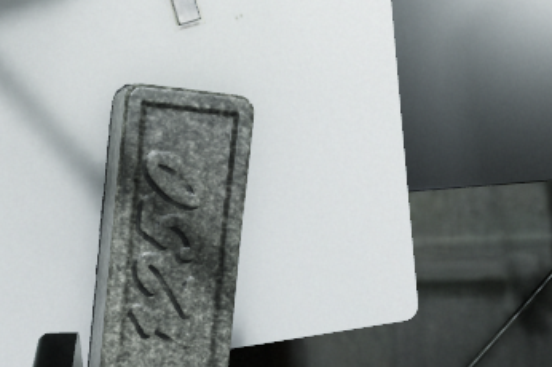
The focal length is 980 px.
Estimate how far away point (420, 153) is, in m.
0.476
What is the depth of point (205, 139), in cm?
37.2
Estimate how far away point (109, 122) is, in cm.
39.1
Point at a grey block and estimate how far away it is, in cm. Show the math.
Position in the image: (197, 174)
Endpoints: (99, 247), (239, 261)
Span in the image = sqrt((239 - 99)^2 + (261 - 247)^2) = 141 px
Real span ≈ 5.5 cm
Distance from the camera = focal length * real span / span in the image = 980 * 5.5 / 141 = 38.2 cm
